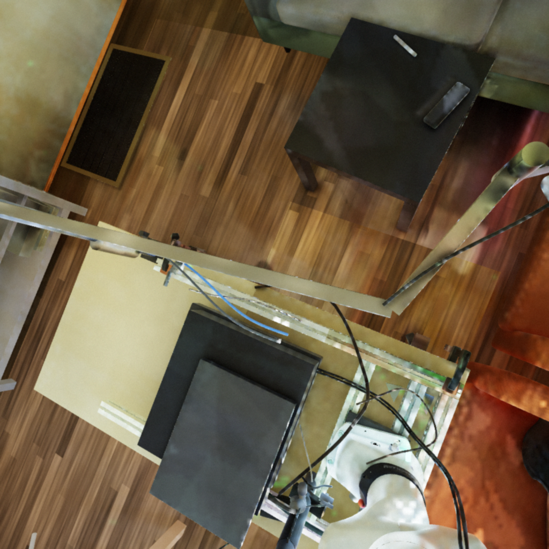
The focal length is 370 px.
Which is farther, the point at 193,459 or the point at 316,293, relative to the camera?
the point at 193,459

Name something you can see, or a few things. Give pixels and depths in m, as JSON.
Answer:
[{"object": "low table", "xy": [352, 105], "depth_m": 1.345}, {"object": "closed laptop", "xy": [198, 467], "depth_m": 0.894}]

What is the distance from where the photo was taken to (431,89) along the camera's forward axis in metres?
1.28

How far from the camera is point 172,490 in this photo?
906 mm

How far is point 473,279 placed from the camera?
5.234 feet

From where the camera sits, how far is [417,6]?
1333 mm

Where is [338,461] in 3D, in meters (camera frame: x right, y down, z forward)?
(0.149, 0.435, 0.854)

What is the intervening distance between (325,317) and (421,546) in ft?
2.06

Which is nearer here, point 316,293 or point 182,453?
point 316,293

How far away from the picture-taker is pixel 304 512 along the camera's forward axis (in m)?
0.78

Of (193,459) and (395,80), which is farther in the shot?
(395,80)

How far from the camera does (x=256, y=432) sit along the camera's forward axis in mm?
867

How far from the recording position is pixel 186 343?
3.157 feet

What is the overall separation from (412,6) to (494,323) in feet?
4.18

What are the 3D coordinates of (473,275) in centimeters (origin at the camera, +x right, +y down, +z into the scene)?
(86.4, 0.3, 159.7)

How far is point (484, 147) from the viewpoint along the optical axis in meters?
1.65

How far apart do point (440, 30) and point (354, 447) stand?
1406 millimetres

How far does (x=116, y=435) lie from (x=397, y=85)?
1.50 meters
